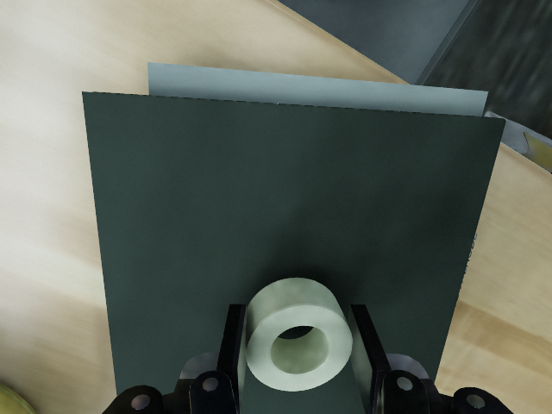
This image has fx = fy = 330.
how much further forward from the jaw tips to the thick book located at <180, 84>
Roughly 2.4 cm.
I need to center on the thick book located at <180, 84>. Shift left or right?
For the thick book located at <180, 84>, it's left.
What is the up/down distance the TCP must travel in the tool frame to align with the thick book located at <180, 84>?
9.8 cm up in the wrist view.
